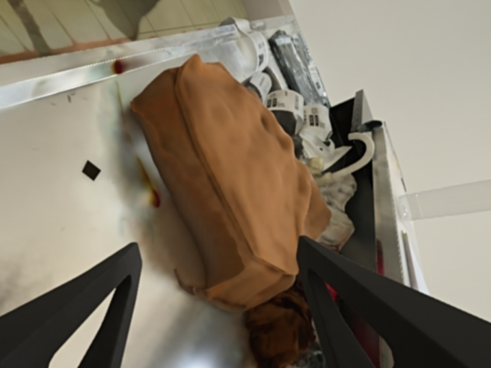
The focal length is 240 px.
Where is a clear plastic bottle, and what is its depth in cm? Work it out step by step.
Location: (435, 203)
Edges: (469, 183), (474, 212)
Size in pixels = √((474 - 469)² + (212 - 183)²) = 29 px
Physical size ≈ 5.8 cm
Distance from the camera = focal length × physical size / size in pixels = 240 × 5.8 / 29 = 48.0 cm
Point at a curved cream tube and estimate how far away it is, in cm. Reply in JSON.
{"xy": [341, 173], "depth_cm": 65.8}
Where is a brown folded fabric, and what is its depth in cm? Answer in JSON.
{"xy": [238, 158], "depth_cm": 31.3}
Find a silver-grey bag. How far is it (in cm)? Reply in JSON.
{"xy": [287, 50], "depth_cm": 92.4}
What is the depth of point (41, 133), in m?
0.250
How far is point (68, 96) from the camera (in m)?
0.279
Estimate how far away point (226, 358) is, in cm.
36.9
